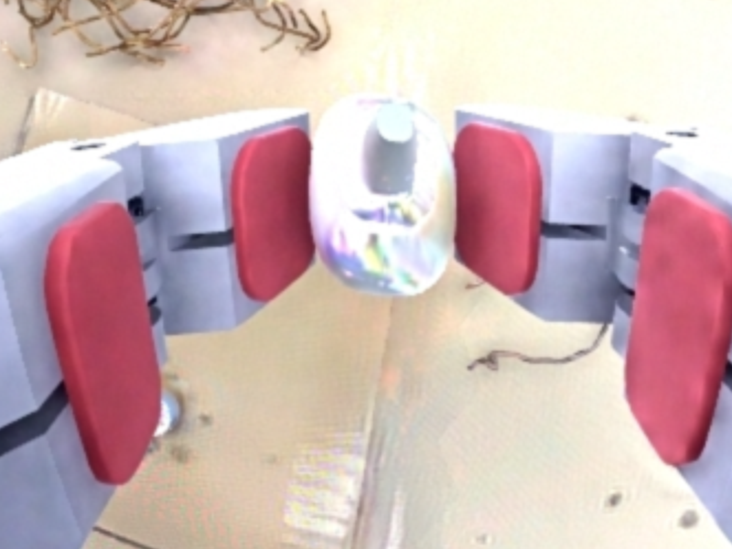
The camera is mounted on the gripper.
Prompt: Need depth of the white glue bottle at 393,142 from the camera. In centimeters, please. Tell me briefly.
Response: Somewhere near 6.3 centimeters.

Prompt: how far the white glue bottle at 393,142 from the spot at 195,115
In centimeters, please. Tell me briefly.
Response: 18.3 centimeters

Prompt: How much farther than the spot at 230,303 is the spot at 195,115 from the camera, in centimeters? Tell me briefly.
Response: Looks like 11.9 centimeters.

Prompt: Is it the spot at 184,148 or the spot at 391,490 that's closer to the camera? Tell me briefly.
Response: Should be the spot at 184,148.

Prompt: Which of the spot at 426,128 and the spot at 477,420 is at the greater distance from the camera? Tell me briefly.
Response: My answer is the spot at 477,420.

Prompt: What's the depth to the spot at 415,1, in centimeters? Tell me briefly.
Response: The camera is 22.5 centimeters from the spot at 415,1.

